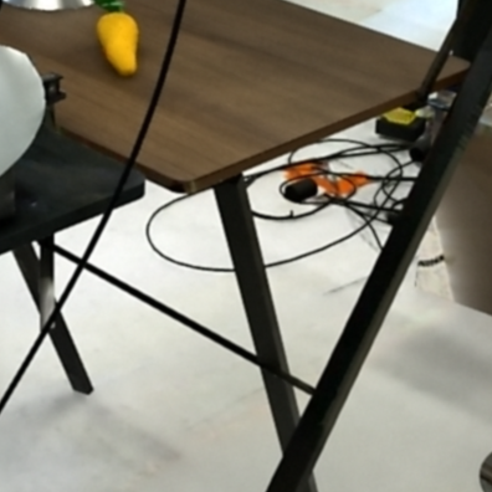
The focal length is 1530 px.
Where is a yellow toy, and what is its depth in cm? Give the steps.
Position in the image: (119, 42)
Edge pixels: (98, 36), (136, 26)
Size in the image = sqrt((136 - 98)^2 + (36 - 26)^2) = 39 px
Physical size: about 4.3 cm
Distance = focal length * physical size / size in the image = 1530 * 4.3 / 39 = 168.7 cm
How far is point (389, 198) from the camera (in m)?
2.925
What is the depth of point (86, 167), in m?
1.408
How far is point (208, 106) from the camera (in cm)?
155.1
